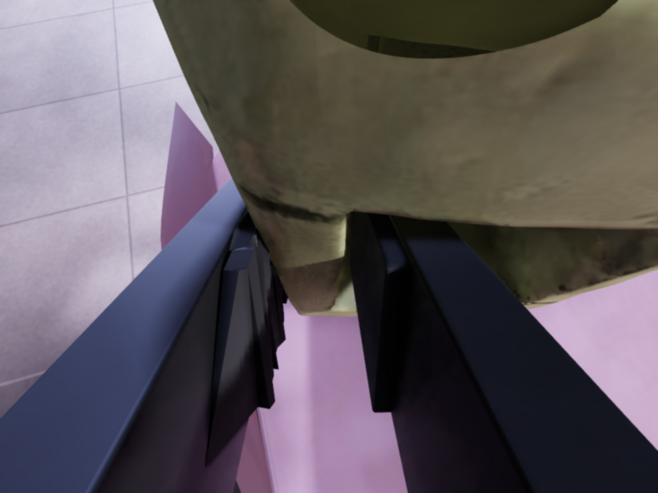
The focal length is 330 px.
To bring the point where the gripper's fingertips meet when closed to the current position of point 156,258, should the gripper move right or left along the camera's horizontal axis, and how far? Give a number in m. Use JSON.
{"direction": "left", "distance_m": 0.017}

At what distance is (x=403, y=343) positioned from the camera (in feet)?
0.140

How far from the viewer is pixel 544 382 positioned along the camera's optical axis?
23mm

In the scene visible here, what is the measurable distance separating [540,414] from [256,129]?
0.086 ft

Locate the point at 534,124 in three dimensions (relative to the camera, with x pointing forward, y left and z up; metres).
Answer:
(0.018, -0.011, 0.007)

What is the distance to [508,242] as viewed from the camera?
93mm

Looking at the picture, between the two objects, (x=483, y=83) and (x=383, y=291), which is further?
(x=383, y=291)

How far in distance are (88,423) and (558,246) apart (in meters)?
0.089

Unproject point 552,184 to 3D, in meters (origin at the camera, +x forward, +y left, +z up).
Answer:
(0.023, -0.016, 0.004)

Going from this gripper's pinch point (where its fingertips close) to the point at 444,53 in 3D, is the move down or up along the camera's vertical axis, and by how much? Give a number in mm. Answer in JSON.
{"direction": "up", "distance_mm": 19}

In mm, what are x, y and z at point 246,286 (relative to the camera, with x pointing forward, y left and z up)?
(40, 10, -5)

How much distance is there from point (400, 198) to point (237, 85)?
1.5 centimetres

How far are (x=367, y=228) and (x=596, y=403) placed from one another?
0.036 meters

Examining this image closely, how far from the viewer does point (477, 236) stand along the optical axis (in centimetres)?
10.1

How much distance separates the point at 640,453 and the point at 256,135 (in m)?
0.030

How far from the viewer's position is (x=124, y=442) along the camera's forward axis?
1.9cm

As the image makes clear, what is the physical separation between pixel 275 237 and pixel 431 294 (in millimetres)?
21

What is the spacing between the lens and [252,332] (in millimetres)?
44

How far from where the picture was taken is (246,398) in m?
0.045

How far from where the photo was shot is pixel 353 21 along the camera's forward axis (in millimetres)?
23

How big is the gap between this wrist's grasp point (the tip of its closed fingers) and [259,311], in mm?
44

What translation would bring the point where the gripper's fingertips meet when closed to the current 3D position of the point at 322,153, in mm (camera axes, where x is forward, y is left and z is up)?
(-61, -2, 0)

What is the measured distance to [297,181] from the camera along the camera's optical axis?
0.093 feet

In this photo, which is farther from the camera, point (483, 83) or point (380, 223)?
point (380, 223)

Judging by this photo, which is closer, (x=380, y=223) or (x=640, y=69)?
(x=640, y=69)
